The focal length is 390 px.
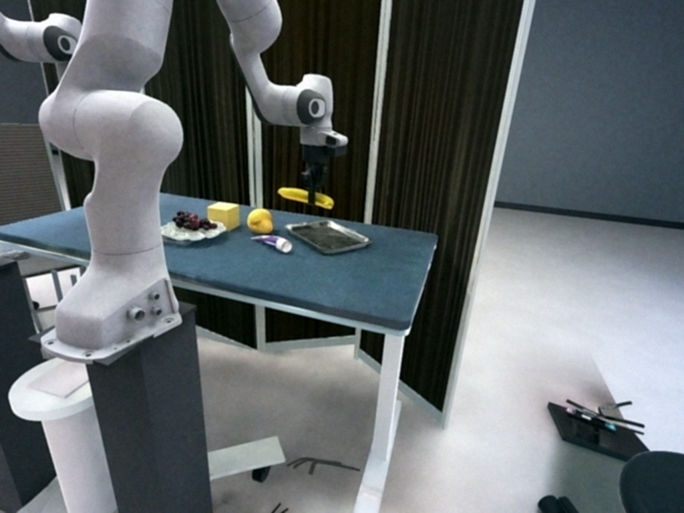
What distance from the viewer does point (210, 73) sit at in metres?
1.467

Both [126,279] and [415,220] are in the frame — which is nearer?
[126,279]

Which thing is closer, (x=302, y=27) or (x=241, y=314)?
(x=302, y=27)

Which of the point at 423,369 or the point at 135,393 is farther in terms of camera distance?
the point at 423,369

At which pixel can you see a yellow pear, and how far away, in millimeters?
(264, 223), 1182 millimeters

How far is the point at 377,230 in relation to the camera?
131.5cm

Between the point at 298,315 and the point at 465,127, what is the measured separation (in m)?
1.056

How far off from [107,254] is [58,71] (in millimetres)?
859

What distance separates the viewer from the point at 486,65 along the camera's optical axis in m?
1.094

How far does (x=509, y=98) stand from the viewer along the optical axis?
1045 mm

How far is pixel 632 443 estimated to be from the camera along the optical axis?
1.426 meters

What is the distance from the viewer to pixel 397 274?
3.231 feet

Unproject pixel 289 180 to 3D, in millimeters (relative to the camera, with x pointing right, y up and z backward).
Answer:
(-208, 301, -1557)

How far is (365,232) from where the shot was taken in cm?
128.7

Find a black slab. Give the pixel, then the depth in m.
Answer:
[584, 435], 1.448 m

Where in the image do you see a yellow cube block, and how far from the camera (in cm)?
[218, 210], 119.5 cm

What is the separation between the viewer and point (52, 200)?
191.6 cm

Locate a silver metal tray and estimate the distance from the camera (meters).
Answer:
[322,236], 1.211 meters

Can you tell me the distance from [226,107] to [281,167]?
0.989 feet

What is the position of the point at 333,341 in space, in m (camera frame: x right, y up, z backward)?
(-0.039, -0.395, -1.821)

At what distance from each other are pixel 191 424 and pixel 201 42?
130.2 centimetres
